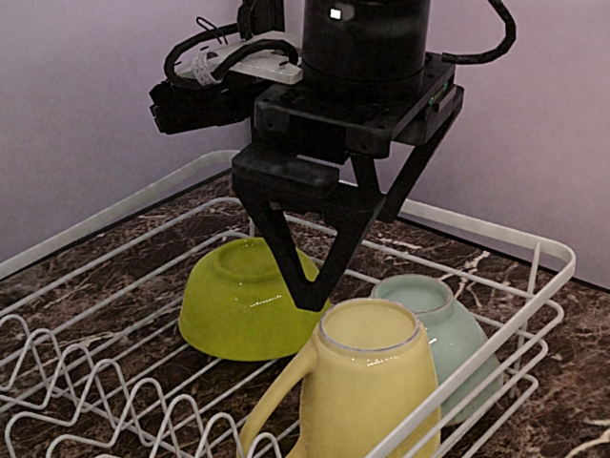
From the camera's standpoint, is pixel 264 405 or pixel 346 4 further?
pixel 264 405

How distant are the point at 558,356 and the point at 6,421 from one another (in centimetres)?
39.2

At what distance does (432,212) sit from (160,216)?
1.134ft

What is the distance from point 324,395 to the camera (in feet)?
1.83

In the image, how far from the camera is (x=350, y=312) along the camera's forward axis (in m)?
0.58

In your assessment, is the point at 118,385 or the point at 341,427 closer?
the point at 341,427

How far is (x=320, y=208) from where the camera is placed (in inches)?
17.82

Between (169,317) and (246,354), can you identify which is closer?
(246,354)

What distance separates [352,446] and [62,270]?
419mm

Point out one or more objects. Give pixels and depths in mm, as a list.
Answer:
- white wire dish rack [456,379]: 547 mm

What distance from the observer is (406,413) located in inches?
21.85

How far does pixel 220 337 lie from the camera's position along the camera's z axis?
72.1 cm

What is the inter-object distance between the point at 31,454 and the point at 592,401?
376mm

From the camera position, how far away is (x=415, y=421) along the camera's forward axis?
20.50 inches

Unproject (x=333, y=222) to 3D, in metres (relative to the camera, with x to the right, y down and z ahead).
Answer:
(0.012, -0.003, 0.456)

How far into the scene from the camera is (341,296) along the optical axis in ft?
2.77

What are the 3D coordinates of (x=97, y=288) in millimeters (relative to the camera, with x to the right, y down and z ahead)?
(-172, 49, 868)

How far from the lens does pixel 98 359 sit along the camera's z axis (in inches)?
30.62
